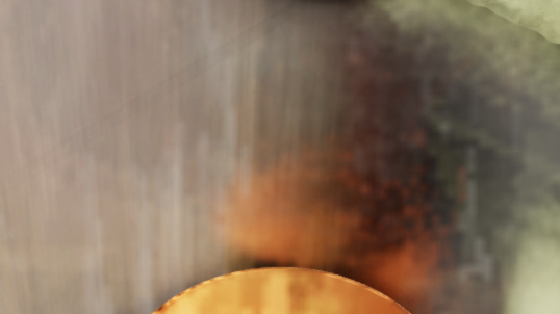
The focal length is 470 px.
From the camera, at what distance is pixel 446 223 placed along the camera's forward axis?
128mm

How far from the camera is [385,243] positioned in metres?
0.133

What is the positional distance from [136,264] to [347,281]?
2.70 inches

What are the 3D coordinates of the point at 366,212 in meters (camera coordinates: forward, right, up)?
(0.132, 0.024, -0.016)

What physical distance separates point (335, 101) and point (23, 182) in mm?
105

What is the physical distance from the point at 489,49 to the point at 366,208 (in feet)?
0.168

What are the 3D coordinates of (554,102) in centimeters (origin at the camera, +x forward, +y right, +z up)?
(11.5, 6.6, 1.3)

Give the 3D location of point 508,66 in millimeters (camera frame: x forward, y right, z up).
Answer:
(114, 55, 22)

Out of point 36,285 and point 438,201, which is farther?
point 36,285

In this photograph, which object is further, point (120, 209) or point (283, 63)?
point (120, 209)

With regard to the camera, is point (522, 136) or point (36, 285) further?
point (36, 285)

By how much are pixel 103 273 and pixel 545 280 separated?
0.441 feet

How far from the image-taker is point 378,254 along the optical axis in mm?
135

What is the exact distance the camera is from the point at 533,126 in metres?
0.117

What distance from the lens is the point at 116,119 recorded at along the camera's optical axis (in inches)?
5.42

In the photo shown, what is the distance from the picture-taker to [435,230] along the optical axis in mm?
130

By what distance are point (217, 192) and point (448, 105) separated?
6.9 cm

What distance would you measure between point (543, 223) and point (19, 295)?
0.562 feet

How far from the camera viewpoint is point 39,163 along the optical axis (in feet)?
0.482

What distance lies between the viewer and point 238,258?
0.471ft

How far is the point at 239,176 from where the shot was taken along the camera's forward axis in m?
0.136
